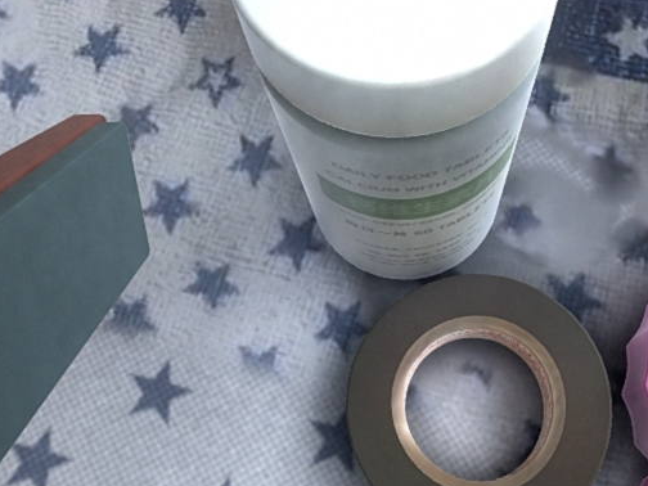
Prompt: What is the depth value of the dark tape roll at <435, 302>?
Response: Approx. 174 millimeters

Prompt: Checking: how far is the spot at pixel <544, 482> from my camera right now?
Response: Approx. 159 millimeters

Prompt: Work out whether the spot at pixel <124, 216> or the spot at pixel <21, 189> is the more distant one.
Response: The spot at pixel <124, 216>

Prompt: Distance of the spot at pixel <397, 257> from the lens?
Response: Approx. 169 millimeters

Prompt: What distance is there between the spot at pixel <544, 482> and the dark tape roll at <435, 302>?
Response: Approx. 47 millimeters

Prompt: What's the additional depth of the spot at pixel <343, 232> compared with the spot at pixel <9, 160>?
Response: Approx. 81 millimeters

